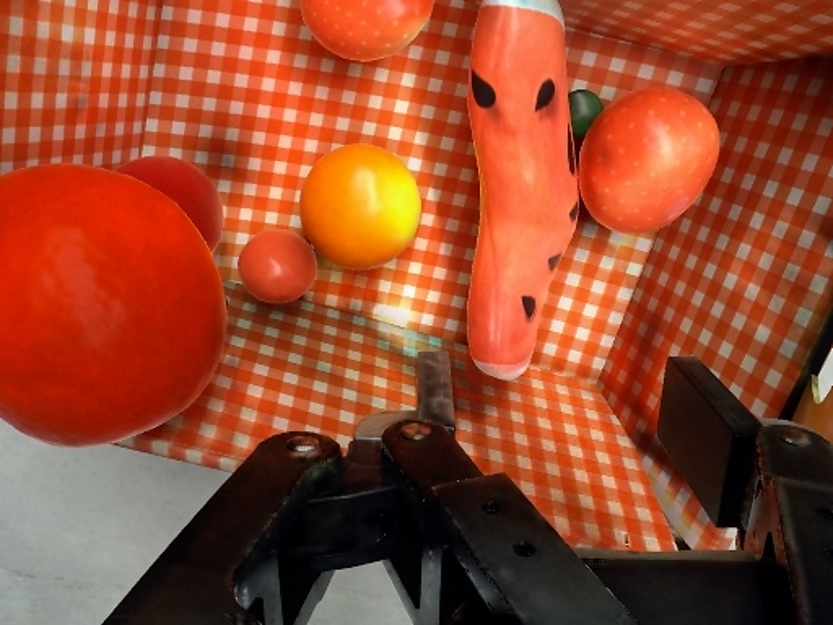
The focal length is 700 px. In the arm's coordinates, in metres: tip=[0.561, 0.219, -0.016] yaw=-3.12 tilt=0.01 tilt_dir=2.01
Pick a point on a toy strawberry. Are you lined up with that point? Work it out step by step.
Toy strawberry: at (667, 158)
Going straight down, the gripper lands at: (511, 292)
Error right in the image ≈ 0.046 m
Error up in the image ≈ 0.046 m
Image right, in the arm's axes = (cos(yaw), sin(yaw)) = (cos(-3.12), sin(-3.12)) = (-1.000, -0.022)
Image up, in the arm's axes = (-sin(yaw), cos(yaw)) = (0.022, -1.000)
Move = error right × image right + error up × image up = 0.046 × (-1.000, -0.022) + 0.046 × (0.022, -1.000) = (-0.045, -0.047) m
New position = tip + move = (0.561, 0.219) + (-0.045, -0.047) = (0.516, 0.172) m
Distance to move = √((-0.045)² + (-0.047)²) = 0.065 m
Lined up (within 0.02 m)? 0.065 ≥ 0.02, so no
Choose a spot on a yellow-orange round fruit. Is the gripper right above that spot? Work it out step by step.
Yellow-orange round fruit: at (379, 217)
Going straight down, the gripper lands at: (511, 292)
Error right in the image ≈ -0.047 m
Error up in the image ≈ 0.020 m
Image right, in the arm's axes = (cos(yaw), sin(yaw)) = (cos(-3.12), sin(-3.12)) = (-1.000, -0.022)
Image up, in the arm's axes = (-sin(yaw), cos(yaw)) = (0.022, -1.000)
Move = error right × image right + error up × image up = -0.047 × (-1.000, -0.022) + 0.020 × (0.022, -1.000) = (0.047, -0.019) m
New position = tip + move = (0.561, 0.219) + (0.047, -0.019) = (0.608, 0.200) m
Distance to move = √(0.047² + (-0.019)²) = 0.051 m
Lined up (within 0.02 m)? 0.051 ≥ 0.02, so no
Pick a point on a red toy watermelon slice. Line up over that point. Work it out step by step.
Red toy watermelon slice: at (544, 209)
Going straight down, the gripper lands at: (511, 292)
Error right in the image ≈ 0.009 m
Error up in the image ≈ 0.029 m
Image right, in the arm's axes = (cos(yaw), sin(yaw)) = (cos(-3.12), sin(-3.12)) = (-1.000, -0.022)
Image up, in the arm's axes = (-sin(yaw), cos(yaw)) = (0.022, -1.000)
Move = error right × image right + error up × image up = 0.009 × (-1.000, -0.022) + 0.029 × (0.022, -1.000) = (-0.008, -0.029) m
New position = tip + move = (0.561, 0.219) + (-0.008, -0.029) = (0.553, 0.190) m
Distance to move = √((-0.008)² + (-0.029)²) = 0.030 m
Lined up already (within 0.02 m)? 0.030 ≥ 0.02, so no
